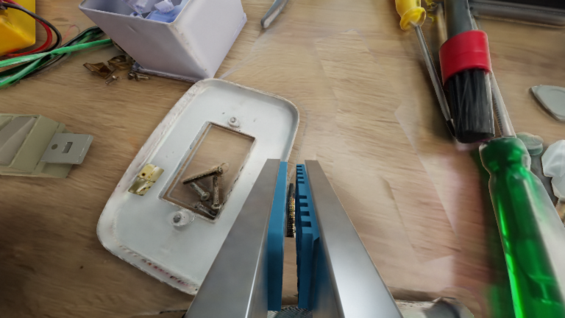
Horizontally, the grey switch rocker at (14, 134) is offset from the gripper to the left.
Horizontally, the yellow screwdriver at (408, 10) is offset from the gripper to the right.
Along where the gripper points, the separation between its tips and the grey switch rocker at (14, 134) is 0.02 meters.
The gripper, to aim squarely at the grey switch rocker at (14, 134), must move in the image up.
